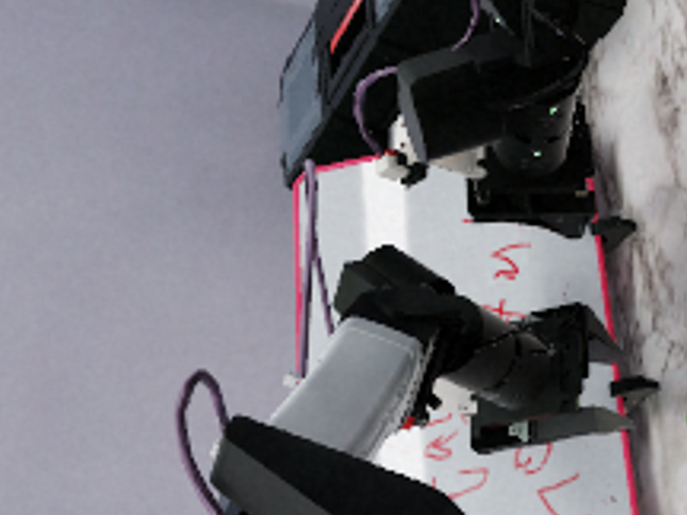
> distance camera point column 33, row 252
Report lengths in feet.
4.4 feet
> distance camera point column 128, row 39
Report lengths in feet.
4.9 feet
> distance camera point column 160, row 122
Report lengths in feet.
4.8 feet
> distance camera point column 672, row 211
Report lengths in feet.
3.3 feet
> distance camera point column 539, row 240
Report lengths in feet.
3.6 feet
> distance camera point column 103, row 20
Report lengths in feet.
4.9 feet
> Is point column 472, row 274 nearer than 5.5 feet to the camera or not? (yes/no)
yes
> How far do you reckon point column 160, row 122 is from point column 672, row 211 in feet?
2.2 feet
